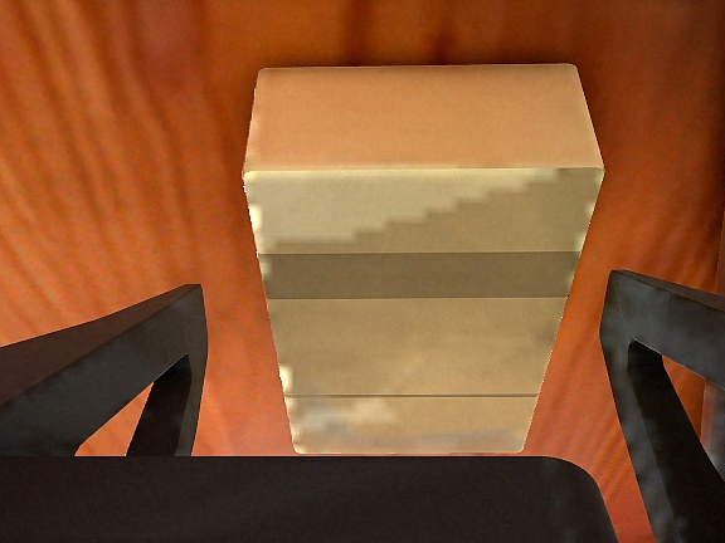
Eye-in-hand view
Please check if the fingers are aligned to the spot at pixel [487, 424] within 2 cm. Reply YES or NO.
NO
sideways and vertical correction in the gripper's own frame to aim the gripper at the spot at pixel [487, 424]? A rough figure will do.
right by 2 cm, then down by 3 cm
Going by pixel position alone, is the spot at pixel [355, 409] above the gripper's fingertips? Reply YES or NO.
NO
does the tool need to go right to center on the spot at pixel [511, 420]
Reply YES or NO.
YES
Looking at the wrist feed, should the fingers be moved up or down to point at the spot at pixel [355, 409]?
down
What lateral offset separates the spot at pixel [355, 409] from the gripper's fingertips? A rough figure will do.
left by 1 cm
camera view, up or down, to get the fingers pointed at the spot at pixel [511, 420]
down
